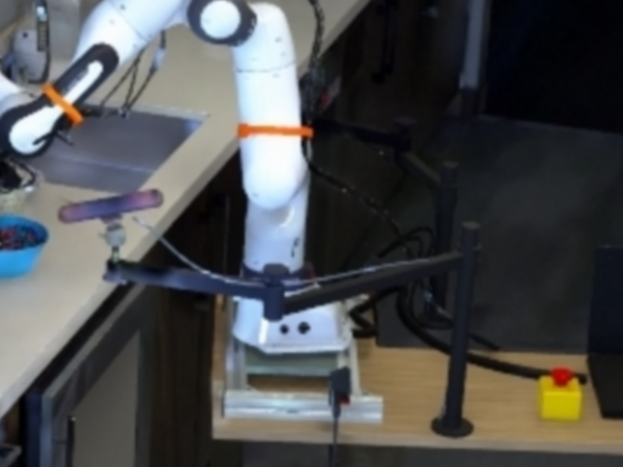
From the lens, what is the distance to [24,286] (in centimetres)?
454.7

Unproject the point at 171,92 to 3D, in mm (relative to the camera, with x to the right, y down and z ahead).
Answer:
(-318, -321, 5602)

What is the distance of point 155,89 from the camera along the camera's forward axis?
5.61m

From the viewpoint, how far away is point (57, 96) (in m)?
4.25

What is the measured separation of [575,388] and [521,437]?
148 millimetres

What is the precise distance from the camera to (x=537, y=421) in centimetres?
443.7

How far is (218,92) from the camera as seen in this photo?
5623mm

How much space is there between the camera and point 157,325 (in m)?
5.02

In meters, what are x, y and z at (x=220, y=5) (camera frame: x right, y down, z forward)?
(-0.157, -0.393, 4.259)

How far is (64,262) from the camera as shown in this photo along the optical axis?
183.43 inches

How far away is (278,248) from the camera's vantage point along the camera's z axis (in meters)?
4.49

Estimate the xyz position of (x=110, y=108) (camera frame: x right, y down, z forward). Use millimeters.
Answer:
(-451, -281, 5544)

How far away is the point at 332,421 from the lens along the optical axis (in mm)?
4394
